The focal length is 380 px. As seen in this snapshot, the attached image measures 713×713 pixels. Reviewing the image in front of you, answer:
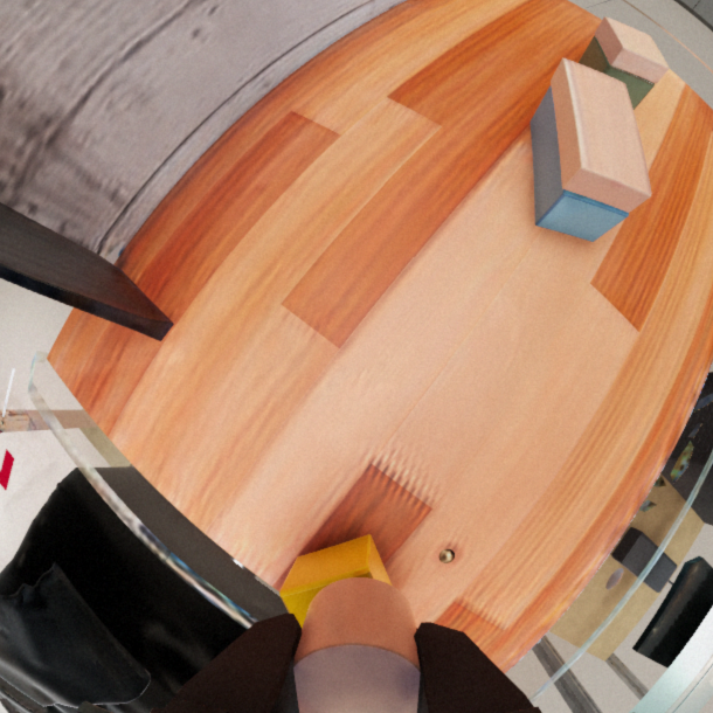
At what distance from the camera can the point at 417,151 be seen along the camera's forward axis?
14.1 centimetres

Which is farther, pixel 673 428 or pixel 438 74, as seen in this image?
pixel 438 74

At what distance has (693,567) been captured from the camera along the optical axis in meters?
0.12

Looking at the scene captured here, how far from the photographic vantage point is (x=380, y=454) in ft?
0.42

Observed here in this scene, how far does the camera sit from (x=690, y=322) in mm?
127

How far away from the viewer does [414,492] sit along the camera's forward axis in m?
0.13

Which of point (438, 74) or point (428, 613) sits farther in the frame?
point (438, 74)

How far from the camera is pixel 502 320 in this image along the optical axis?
0.13 meters

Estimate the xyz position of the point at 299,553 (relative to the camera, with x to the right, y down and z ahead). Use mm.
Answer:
(-22, 72, 125)

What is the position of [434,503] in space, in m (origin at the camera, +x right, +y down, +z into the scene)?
(0.028, 0.052, 0.125)

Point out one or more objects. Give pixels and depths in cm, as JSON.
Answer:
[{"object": "natural wood block", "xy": [608, 159], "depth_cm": 9.2}, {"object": "wooden cylinder", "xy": [343, 664], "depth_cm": 5.4}, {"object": "blue block", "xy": [586, 216], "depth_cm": 11.6}]

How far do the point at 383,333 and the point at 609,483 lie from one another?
109mm

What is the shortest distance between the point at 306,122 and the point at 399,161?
47 mm

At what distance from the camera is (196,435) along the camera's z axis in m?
0.13

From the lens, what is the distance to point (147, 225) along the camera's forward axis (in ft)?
0.47

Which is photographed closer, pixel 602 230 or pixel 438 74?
pixel 602 230

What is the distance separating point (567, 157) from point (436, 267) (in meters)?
0.06

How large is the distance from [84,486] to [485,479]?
1.287ft
